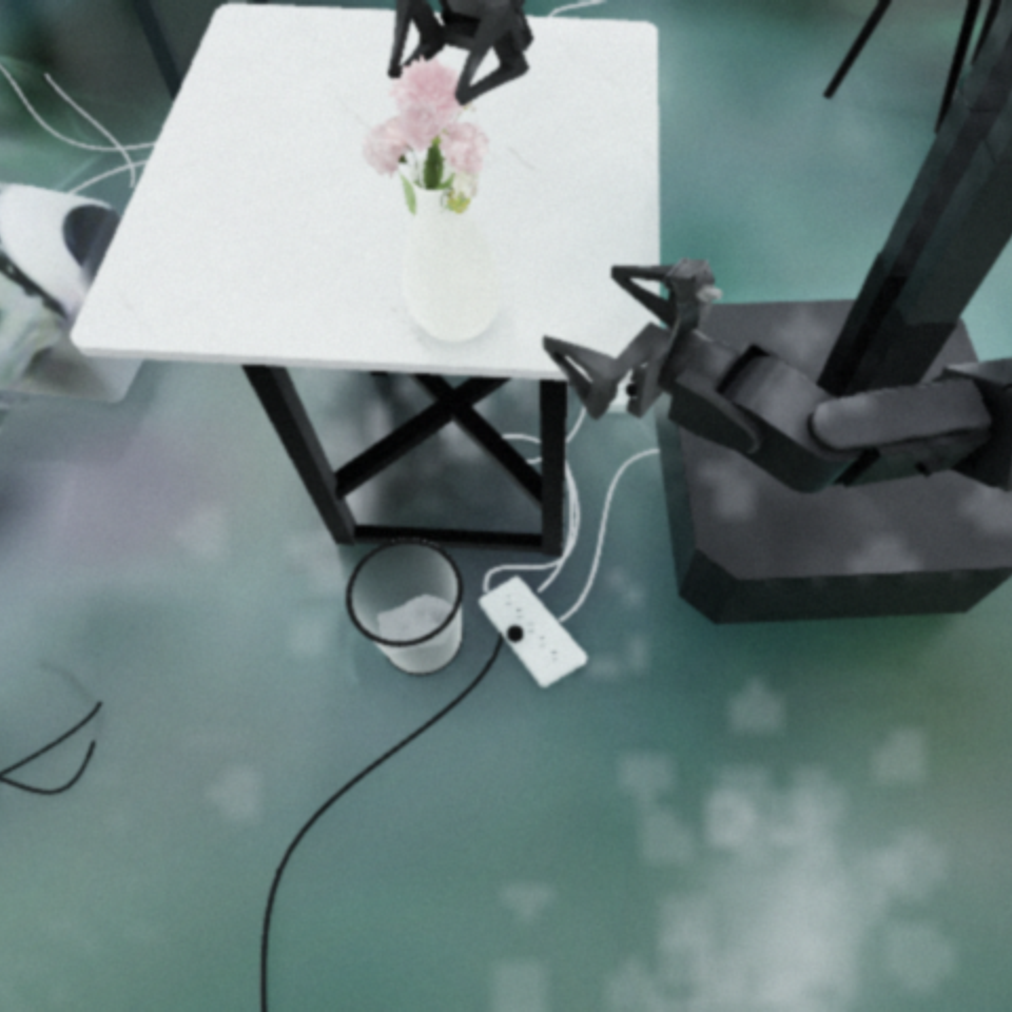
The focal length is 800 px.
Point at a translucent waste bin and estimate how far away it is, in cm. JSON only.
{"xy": [426, 587], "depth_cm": 151.6}
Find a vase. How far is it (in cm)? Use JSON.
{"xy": [460, 268], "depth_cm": 85.1}
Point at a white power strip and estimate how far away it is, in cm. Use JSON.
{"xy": [553, 656], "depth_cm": 149.0}
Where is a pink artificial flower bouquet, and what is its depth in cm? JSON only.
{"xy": [435, 89], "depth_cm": 72.6}
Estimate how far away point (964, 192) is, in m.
0.97
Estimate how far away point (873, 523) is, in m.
1.38
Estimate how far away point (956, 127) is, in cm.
98.6
